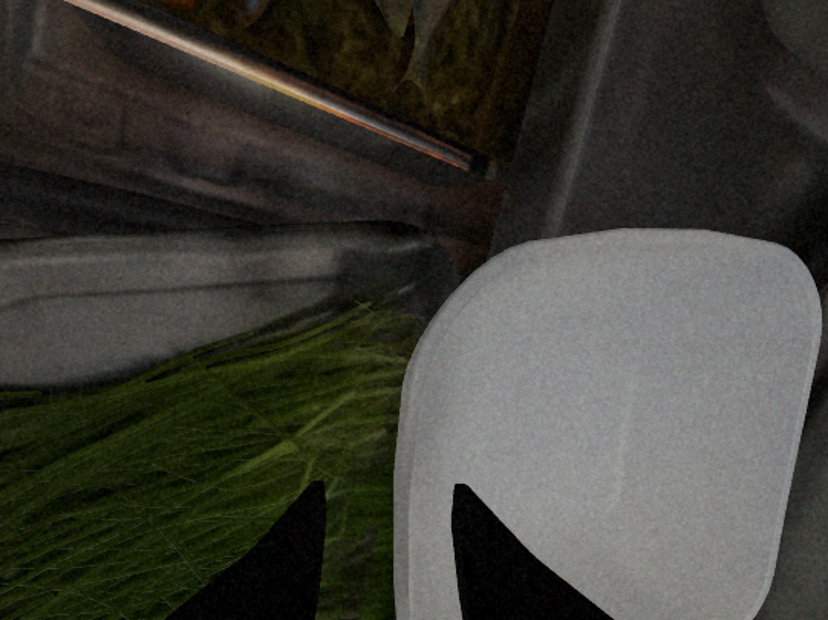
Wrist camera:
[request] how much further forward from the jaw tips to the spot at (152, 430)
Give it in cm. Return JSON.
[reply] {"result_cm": 11.0}
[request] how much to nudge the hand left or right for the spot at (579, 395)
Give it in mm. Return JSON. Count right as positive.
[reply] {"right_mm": 79}
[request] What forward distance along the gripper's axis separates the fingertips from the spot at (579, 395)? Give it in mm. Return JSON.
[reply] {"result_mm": 65}
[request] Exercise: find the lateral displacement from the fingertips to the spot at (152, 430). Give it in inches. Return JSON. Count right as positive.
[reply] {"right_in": -5.4}
